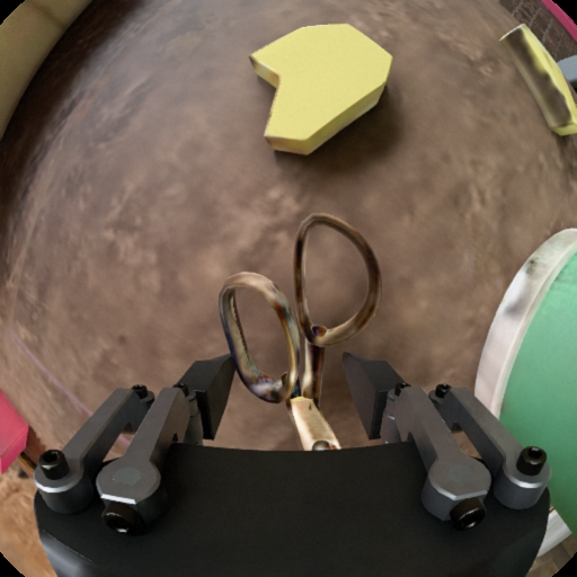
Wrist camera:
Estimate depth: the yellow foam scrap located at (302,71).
around 11.3cm
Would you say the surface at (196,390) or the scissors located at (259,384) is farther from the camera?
the scissors located at (259,384)
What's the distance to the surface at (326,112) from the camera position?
around 11.7cm
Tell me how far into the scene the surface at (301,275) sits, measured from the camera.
around 11.4cm
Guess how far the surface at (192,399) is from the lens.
around 7.2cm
